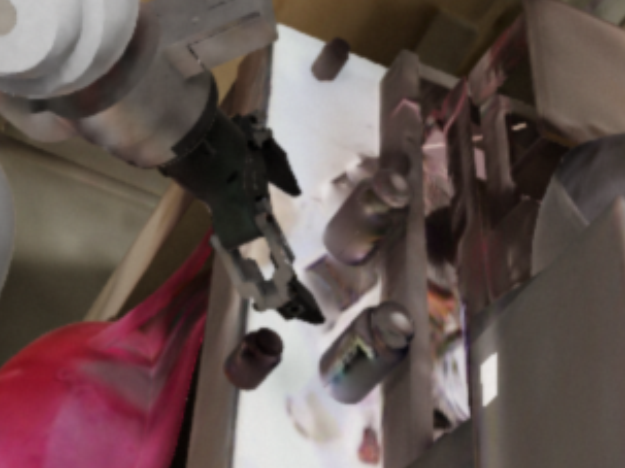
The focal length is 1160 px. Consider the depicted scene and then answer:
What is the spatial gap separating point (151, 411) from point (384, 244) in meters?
0.33

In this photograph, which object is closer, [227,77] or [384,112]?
[384,112]

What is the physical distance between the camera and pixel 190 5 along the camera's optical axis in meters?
0.58

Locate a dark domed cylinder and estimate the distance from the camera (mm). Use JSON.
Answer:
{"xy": [353, 374], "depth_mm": 871}

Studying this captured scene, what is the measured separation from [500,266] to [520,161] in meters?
0.10

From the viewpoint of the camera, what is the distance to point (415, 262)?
37.87 inches

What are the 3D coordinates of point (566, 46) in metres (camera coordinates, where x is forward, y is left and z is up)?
(1.006, -0.216, 0.160)

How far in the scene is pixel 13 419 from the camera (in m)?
1.12

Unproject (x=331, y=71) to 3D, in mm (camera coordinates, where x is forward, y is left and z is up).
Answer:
(1112, -18, 156)

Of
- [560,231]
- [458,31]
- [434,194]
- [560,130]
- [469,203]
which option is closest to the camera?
[560,231]

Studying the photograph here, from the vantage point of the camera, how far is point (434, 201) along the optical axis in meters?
1.08

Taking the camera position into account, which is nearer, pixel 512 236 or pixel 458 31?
pixel 512 236

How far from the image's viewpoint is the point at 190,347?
1.14m

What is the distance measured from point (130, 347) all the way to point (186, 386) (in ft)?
0.40

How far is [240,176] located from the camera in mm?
668

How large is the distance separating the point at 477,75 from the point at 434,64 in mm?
865

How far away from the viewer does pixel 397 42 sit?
6.344ft

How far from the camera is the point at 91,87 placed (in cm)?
58.9
